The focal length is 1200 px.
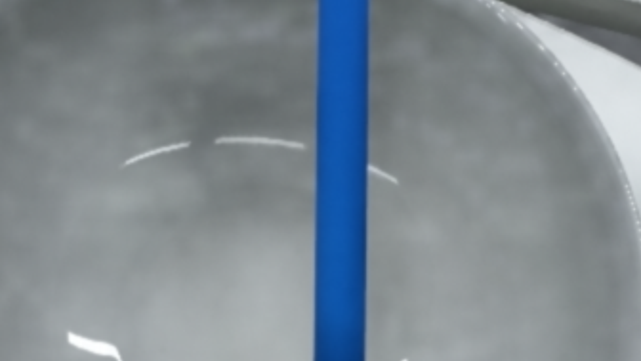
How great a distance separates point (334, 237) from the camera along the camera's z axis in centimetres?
18.5

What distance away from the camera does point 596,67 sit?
1.033 ft

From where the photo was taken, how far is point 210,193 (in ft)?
0.984

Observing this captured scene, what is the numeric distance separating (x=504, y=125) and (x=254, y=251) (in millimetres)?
76

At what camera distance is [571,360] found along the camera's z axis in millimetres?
246

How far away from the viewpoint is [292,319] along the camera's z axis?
29.5 centimetres

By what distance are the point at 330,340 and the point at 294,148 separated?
11.7cm

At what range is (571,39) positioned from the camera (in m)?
0.317

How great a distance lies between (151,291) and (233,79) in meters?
0.056

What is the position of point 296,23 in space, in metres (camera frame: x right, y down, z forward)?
(-0.005, -0.035, 0.270)

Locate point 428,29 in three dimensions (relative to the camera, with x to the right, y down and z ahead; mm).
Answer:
(23, -31, 251)

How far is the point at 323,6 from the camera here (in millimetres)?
187

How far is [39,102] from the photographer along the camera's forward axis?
0.266m

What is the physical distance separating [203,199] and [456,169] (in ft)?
0.211

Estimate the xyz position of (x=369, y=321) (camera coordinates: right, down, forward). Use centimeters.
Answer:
(1.2, 3.5, 29.5)

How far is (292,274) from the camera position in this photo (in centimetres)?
29.7
